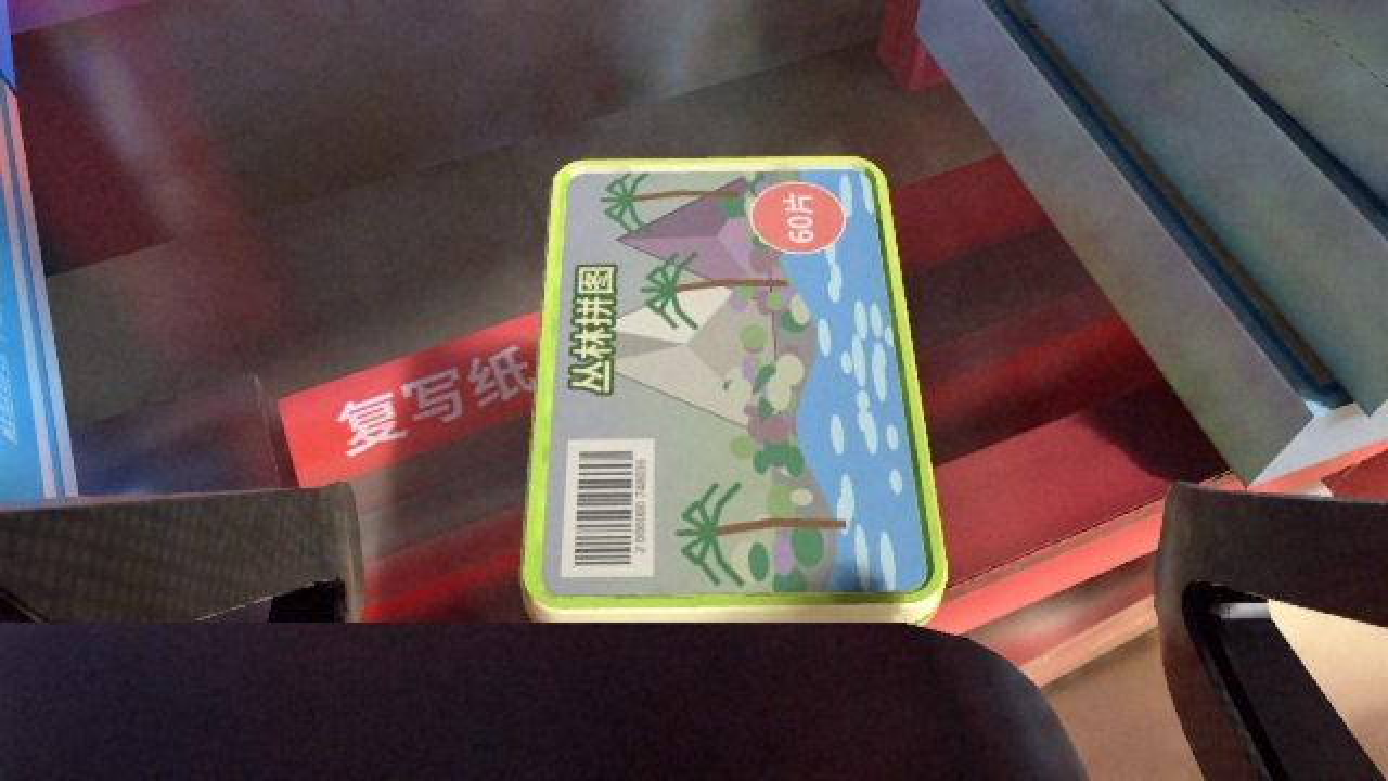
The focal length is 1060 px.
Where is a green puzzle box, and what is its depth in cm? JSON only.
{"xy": [734, 361], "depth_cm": 18.1}
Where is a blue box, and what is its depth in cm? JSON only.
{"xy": [1072, 207], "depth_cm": 21.5}
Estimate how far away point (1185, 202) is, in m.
0.193
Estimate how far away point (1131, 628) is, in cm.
32.1
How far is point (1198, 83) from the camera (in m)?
0.180
